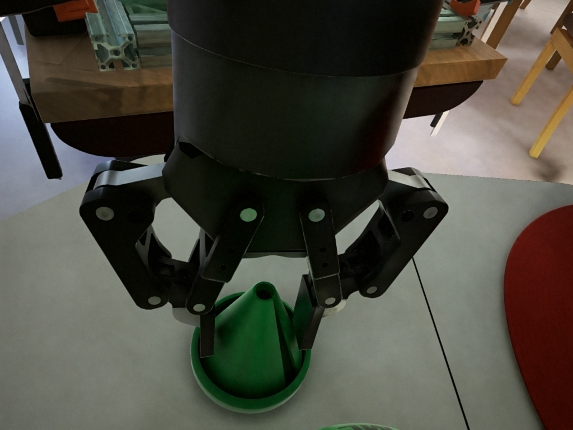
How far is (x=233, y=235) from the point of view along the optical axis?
0.14 metres

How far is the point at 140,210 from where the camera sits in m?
0.14

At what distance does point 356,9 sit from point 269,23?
18mm

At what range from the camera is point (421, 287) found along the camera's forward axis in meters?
0.30

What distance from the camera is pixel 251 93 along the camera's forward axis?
0.319ft

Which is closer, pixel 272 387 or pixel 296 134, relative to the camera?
pixel 296 134

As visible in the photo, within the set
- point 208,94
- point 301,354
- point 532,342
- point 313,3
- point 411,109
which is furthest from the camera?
point 411,109

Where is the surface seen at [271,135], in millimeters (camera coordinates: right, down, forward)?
(-4, -20, 102)

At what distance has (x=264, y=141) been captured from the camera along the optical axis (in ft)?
0.34

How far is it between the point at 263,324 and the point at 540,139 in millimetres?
1897

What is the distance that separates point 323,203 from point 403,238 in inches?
1.77

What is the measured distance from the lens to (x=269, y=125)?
0.10 meters

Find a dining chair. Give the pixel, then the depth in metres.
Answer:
[569, 60], 1.641 metres

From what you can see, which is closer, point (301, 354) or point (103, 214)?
point (103, 214)

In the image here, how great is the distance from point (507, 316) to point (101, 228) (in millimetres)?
286

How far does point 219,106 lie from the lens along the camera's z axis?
0.338 feet

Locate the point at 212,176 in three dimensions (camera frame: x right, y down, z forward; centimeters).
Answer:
(-2.5, -1.3, 13.5)

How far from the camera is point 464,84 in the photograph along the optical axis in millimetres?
586
